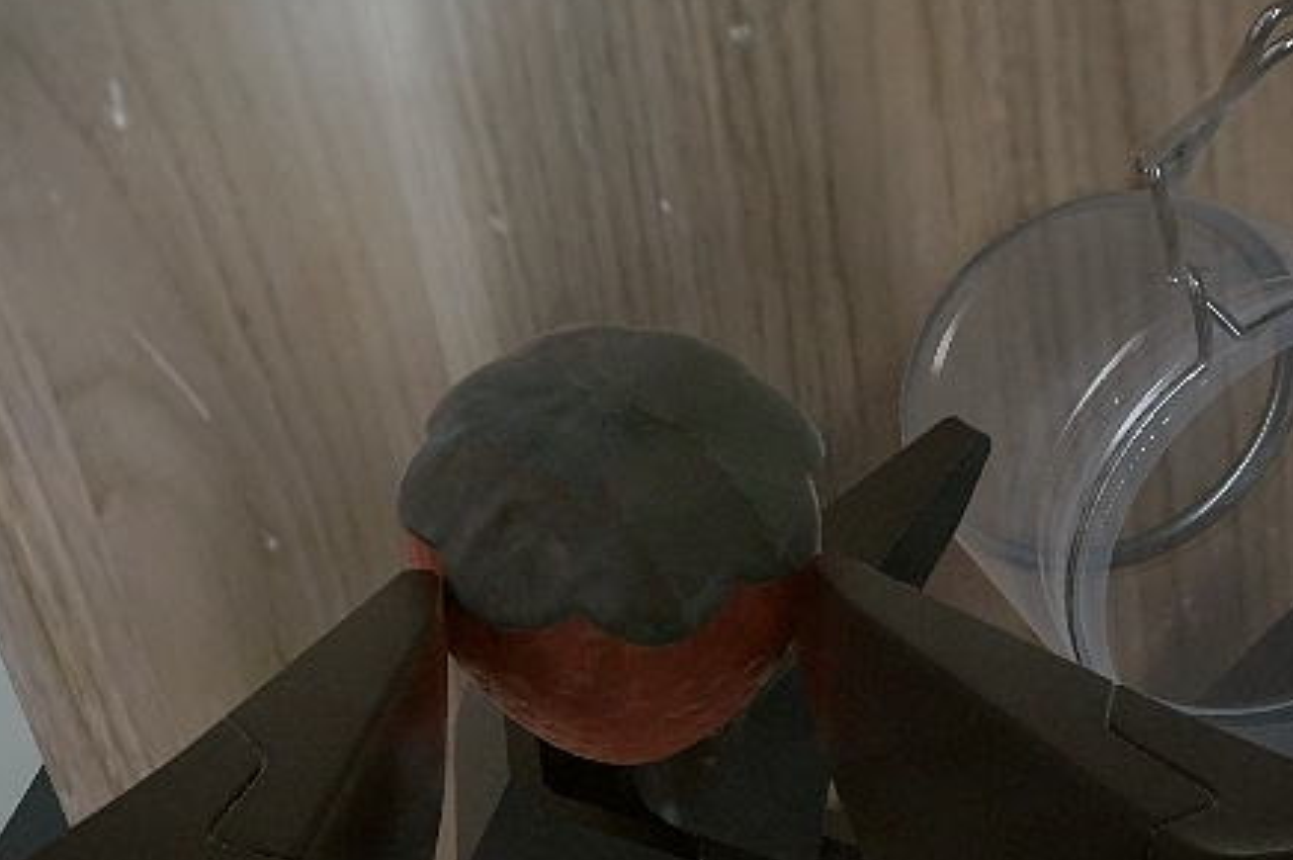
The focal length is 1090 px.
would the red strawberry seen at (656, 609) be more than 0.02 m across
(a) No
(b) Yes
b
